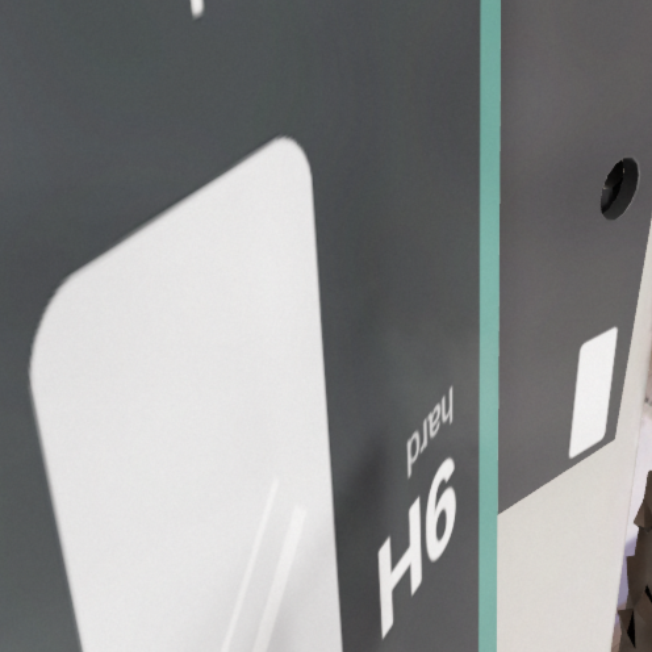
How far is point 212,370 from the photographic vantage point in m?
0.098

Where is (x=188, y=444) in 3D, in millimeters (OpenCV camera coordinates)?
(-11, 10, 97)

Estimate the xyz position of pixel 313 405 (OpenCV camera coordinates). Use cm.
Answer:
(-0.1, 0.8, 11.6)

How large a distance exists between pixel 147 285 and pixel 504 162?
0.275 feet

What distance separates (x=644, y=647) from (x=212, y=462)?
0.039m

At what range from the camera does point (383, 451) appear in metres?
0.133

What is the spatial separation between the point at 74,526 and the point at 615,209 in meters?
0.127

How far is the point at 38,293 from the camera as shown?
0.077m

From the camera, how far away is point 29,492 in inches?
3.15

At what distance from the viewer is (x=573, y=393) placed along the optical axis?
19.7 centimetres

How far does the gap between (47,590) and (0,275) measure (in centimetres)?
2.4

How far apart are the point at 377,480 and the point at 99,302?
0.058 m

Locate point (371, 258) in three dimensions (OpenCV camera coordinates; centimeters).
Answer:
(0.5, -0.7, 12.2)

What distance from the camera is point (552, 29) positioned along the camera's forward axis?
158mm

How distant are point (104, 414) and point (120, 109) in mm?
22

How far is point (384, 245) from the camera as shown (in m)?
0.124

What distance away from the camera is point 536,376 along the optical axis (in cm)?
18.6

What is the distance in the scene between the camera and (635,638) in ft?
0.332
